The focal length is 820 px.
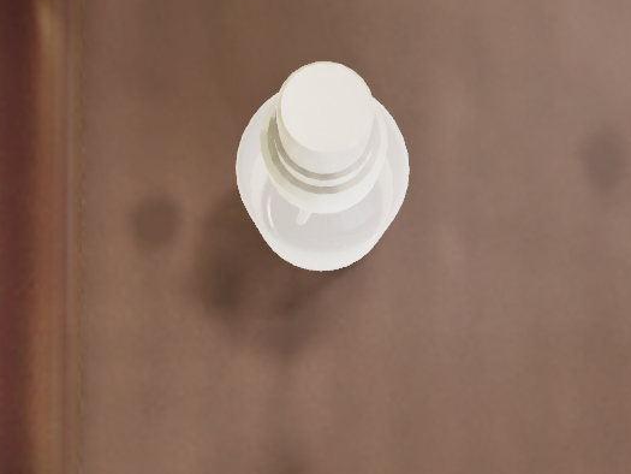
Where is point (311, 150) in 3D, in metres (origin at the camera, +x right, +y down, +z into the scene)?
(0.000, -0.012, 0.119)

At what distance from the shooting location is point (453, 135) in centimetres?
21.9

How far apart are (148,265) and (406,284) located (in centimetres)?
6.8

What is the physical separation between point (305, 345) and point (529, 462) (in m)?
0.067

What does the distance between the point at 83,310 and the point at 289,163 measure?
0.104 metres

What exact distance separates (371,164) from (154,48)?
0.344 ft

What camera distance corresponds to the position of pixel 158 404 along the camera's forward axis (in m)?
0.212

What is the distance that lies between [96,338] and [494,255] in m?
0.106

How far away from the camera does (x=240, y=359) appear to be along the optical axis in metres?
0.213

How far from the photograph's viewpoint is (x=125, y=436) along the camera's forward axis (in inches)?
8.30

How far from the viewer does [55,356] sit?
0.211 metres

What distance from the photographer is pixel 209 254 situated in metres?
0.216

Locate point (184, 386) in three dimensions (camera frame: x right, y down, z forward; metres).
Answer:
(-0.034, 0.039, 0.212)

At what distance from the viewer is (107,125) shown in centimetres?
22.0

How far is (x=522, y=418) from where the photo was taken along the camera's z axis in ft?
0.692

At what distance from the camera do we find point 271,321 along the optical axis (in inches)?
8.42

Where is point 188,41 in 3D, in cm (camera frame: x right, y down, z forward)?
(-3.3, -5.1, 22.2)

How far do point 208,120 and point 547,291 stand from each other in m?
0.100
